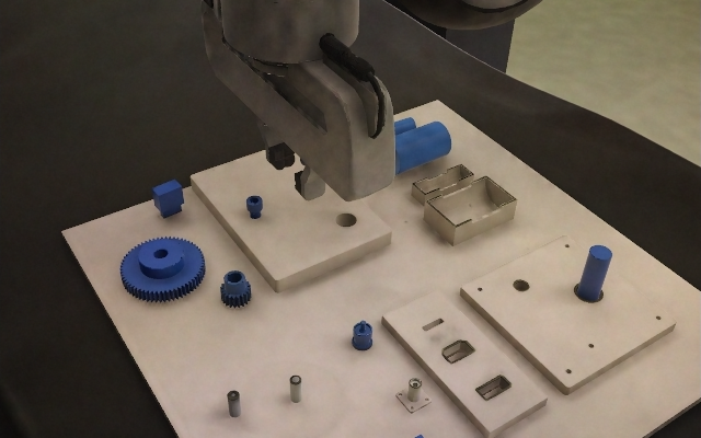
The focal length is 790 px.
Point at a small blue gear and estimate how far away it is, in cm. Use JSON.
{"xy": [234, 280], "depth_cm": 57.5}
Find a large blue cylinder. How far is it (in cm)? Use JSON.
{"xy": [434, 140], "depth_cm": 69.4}
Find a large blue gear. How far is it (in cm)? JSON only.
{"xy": [148, 271], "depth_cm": 57.4}
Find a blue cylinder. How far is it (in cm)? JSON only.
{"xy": [593, 267], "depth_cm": 55.5}
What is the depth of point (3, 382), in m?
0.521
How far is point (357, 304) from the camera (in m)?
0.577
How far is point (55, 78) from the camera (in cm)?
82.6
